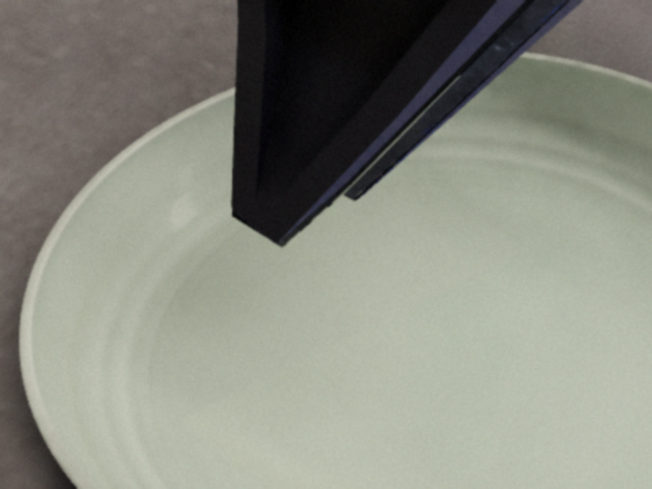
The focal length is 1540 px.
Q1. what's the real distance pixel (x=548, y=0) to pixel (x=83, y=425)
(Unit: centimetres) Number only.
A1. 16.1

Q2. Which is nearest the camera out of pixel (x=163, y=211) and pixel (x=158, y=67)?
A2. pixel (x=163, y=211)

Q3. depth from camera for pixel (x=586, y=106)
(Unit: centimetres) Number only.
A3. 42.8

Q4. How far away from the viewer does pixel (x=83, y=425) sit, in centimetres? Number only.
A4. 35.6

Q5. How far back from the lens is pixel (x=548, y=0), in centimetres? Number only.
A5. 25.2

